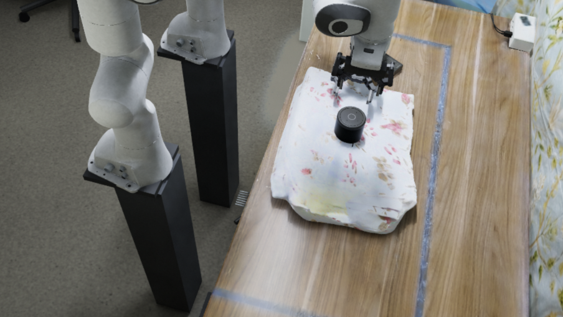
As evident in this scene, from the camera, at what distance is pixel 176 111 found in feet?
9.027

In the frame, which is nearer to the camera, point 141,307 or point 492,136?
point 492,136

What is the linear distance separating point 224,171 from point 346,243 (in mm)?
930

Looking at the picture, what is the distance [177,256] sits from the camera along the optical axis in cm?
175.5

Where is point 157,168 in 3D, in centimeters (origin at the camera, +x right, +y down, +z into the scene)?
(-32.4, 2.5, 141.3)

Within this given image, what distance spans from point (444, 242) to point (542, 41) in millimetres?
629

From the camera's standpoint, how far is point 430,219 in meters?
1.429

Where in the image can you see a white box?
[522,27]

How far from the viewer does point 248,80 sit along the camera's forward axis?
9.519 feet

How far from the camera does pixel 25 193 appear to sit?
242.6 cm

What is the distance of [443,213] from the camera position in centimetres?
144.4

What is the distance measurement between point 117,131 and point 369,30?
2.052 ft

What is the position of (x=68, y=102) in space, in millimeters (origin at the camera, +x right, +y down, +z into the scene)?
(-1080, -286, 2753)

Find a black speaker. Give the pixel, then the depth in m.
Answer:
(349,129), 1.452 m

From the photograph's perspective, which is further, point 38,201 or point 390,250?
point 38,201

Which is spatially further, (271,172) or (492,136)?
(492,136)

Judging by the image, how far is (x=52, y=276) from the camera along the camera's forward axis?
2.205 meters

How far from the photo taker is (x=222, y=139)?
2.033m

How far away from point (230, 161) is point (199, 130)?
0.781ft
